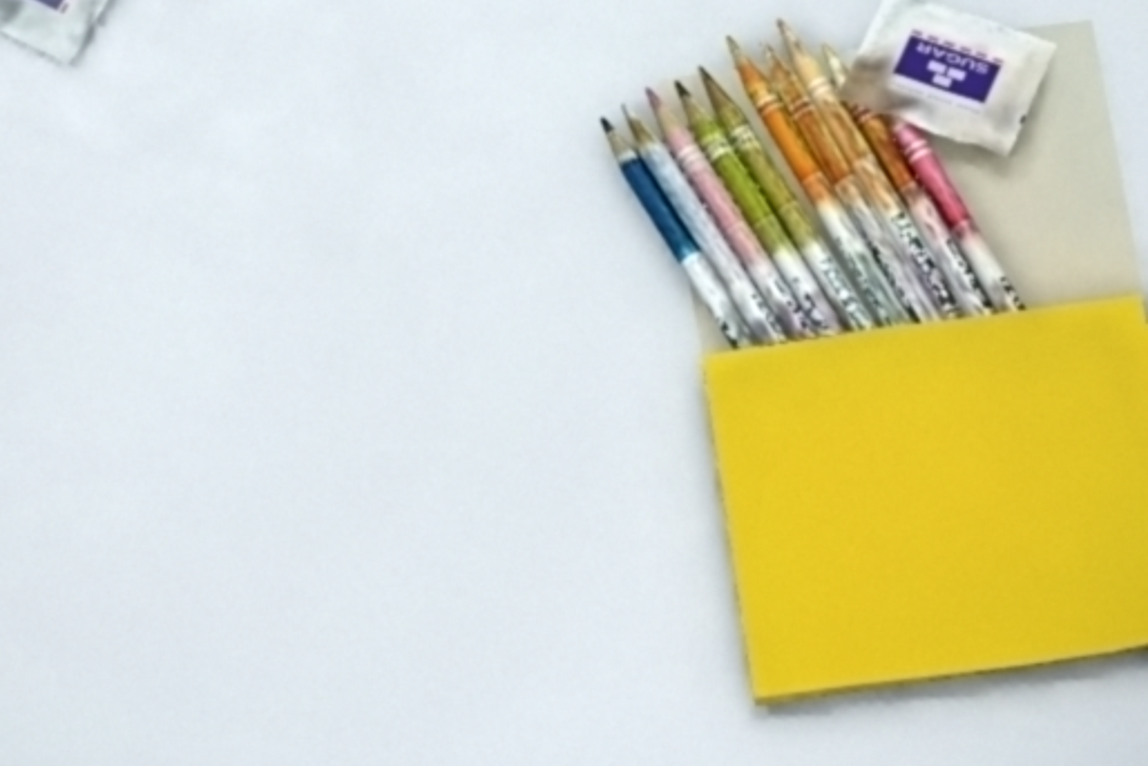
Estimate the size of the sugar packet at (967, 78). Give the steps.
Actual span ~ 5.0 cm
Endpoints: (864, 42), (1031, 101)
Span in the image = sqrt((1031 - 864)**2 + (101 - 42)**2) = 177 px
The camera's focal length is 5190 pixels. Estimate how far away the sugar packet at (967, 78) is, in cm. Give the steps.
Depth = focal length * actual span / span in the image = 5190 * 5.0 / 177 = 146.6 cm
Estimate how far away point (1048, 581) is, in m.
1.38
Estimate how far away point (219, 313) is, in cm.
144.7
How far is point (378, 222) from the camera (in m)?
1.45
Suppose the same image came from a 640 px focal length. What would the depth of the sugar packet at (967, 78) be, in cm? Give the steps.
Depth = focal length * actual span / span in the image = 640 * 5.0 / 177 = 18.1 cm
